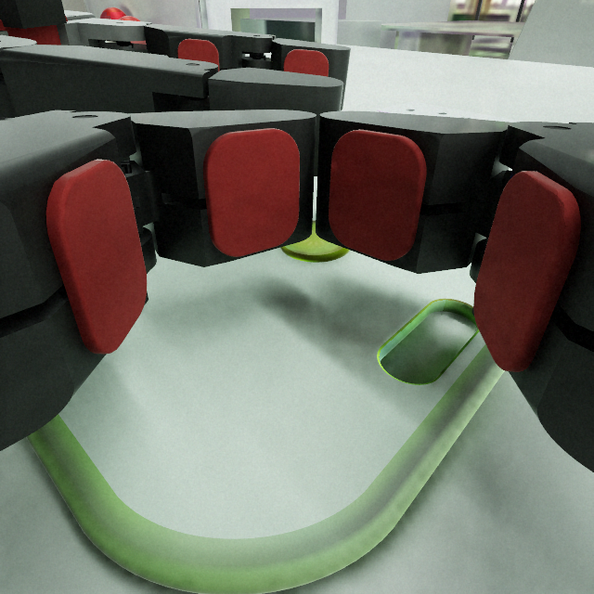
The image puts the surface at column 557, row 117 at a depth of 41.4 centimetres.
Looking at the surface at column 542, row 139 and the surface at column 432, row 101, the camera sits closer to the surface at column 542, row 139.
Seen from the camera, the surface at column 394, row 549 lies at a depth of 8.6 centimetres.
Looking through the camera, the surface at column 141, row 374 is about 11.7 centimetres away.
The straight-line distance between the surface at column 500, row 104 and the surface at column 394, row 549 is 51.9 centimetres.
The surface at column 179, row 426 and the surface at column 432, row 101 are 49.9 centimetres apart.
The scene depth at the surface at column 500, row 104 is 46.7 centimetres.
